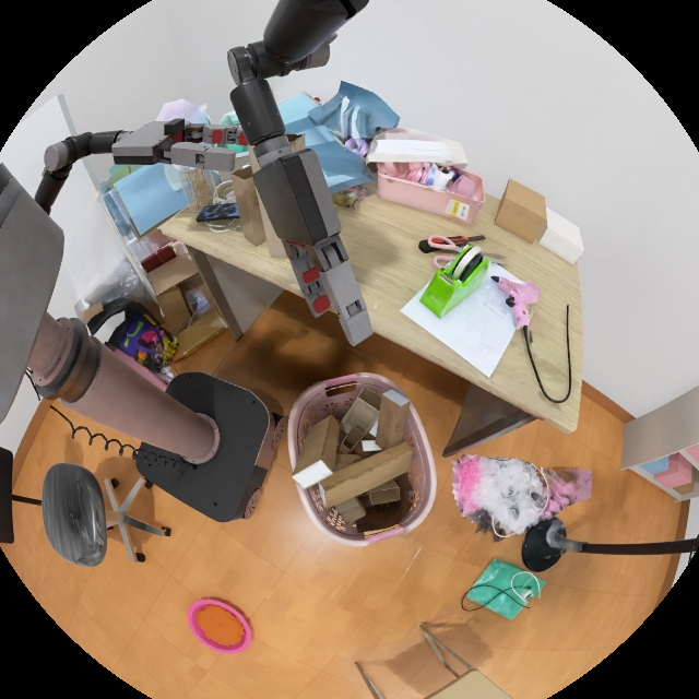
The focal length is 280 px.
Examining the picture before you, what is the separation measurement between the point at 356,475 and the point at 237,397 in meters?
0.538

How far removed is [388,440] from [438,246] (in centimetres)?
56.2

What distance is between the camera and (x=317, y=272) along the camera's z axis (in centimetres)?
43.6

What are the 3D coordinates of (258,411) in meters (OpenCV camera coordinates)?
(-0.328, 0.222, 0.941)

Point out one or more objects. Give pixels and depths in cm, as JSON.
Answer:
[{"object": "office chair", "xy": [82, 507], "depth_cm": 50.0}, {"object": "white paper sheet", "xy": [487, 308], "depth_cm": 55.1}, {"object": "pink glue gun", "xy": [523, 305], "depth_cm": 53.7}, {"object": "green plastic bag", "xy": [512, 583], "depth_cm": 78.0}, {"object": "stool", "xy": [427, 631], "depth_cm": 66.2}]

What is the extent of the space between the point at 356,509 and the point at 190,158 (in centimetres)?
94.2

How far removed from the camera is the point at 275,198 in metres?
0.309

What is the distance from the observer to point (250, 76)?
0.195 m

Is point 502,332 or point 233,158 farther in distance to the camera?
point 502,332

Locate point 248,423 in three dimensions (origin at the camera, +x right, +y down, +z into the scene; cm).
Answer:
(-36.0, 26.3, 91.7)

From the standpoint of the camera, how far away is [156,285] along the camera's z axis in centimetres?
113.5

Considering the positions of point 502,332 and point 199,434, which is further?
point 199,434

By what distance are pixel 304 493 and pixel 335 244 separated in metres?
0.591

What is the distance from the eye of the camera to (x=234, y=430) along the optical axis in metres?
0.900

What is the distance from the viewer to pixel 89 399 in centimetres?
34.0

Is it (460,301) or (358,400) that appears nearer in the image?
(460,301)

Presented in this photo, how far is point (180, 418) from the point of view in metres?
0.655

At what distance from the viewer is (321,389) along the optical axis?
814 mm
